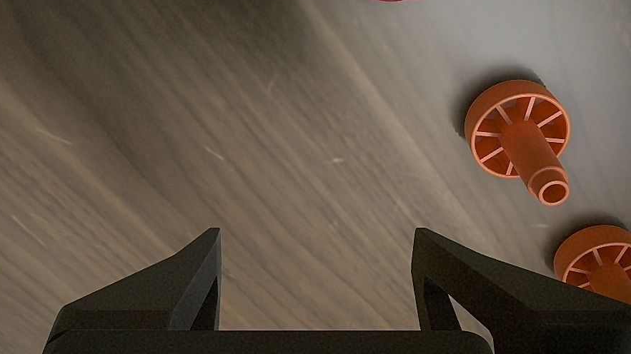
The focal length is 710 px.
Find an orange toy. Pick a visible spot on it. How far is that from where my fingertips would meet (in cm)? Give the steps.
Where the fingertips would meet: pixel (316, 248), depth ≈ 19.2 cm
Orange toy: pixel (523, 141), depth ≈ 23.1 cm
Forward = object depth - fingertip depth = 23.1 - 19.2 = 3.9 cm
Right of the fingertips ≈ 7.0 cm
Down from the fingertips ≈ -3.1 cm
Distance = √(forward² + right² + down²) = √(3.9² + 7.0² + (-3.1)²) = 8.6 cm
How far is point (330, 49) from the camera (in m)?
0.244
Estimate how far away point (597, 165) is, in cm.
26.8
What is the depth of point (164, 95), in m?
0.254
